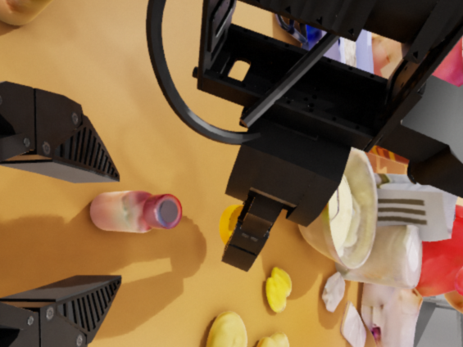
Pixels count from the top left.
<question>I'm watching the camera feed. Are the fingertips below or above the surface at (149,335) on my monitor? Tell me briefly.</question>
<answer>The fingertips appear above the surface at (149,335) in the photo.</answer>
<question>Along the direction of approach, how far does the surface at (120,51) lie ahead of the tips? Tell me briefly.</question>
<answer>Roughly 102 millimetres ahead of the tips.</answer>
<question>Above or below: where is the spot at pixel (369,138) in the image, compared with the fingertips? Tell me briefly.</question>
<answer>In the image, the spot at pixel (369,138) is above the fingertips.</answer>
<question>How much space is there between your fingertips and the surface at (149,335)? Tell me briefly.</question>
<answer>168 millimetres, roughly.</answer>
